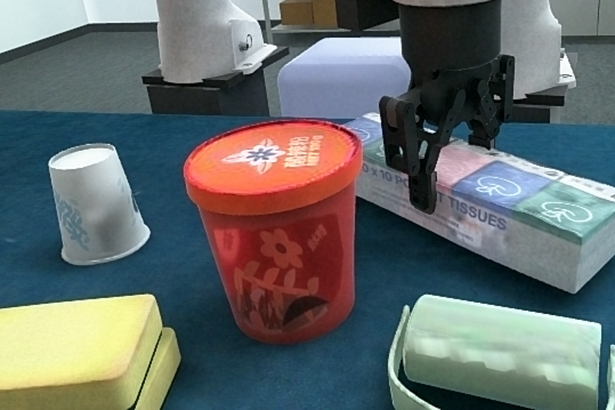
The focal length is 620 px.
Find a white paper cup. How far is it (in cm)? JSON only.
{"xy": [87, 233], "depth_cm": 51.5}
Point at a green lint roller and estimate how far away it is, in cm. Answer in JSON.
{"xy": [553, 351], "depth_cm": 31.8}
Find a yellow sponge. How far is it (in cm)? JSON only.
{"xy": [164, 356], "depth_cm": 37.2}
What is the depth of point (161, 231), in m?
0.566
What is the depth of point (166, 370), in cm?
37.2
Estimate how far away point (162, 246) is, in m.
0.542
